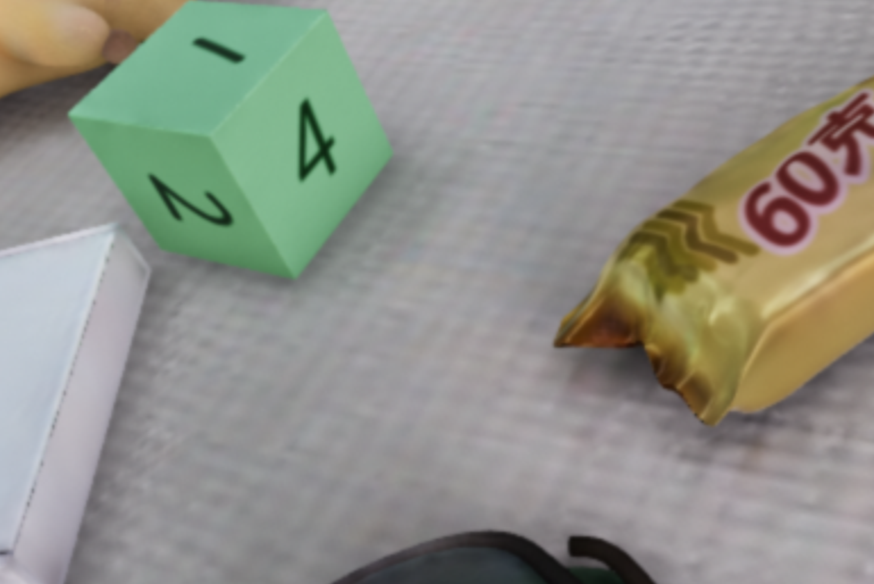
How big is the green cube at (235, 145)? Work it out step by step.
Actual size: about 9.8 cm
Edge pixels: (146, 229), (343, 45)
Size in pixels = sqrt((343 - 146)^2 + (229 - 45)^2) = 270 px
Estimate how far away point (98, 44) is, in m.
0.46
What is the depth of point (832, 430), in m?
0.29
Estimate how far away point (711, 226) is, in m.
0.30
